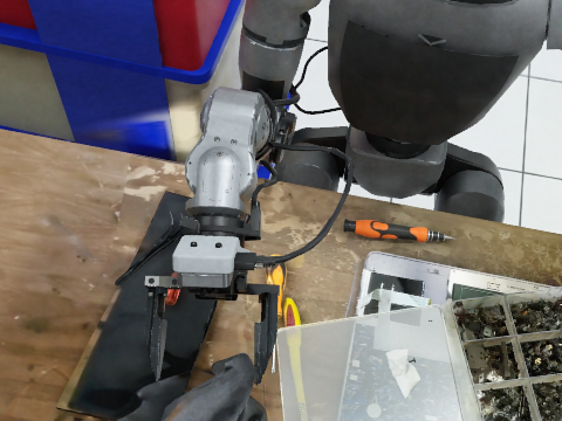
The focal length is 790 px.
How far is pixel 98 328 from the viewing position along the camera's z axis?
86.7 centimetres

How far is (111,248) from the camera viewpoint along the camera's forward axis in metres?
0.925

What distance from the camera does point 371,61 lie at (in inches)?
30.44

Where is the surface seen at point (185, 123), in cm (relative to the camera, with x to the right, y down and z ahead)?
(-11.8, -10.8, 98.3)

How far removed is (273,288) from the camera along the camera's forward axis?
706mm

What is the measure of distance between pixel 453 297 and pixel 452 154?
10.13 inches

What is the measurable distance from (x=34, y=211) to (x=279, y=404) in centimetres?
37.2

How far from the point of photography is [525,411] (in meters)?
0.806

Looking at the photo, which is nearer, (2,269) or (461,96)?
(461,96)

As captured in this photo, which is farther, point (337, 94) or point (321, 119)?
point (321, 119)

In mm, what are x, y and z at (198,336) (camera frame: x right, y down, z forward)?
(-89, 137, 863)

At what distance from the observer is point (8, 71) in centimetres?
100.7

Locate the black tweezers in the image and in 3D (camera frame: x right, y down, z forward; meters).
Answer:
(157,248), at (-0.141, 0.044, 0.912)

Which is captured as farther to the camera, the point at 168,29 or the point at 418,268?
the point at 418,268

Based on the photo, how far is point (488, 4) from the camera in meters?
0.706

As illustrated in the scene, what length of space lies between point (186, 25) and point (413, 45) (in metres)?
0.244

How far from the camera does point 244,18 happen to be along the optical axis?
0.785m

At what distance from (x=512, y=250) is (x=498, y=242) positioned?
0.019m
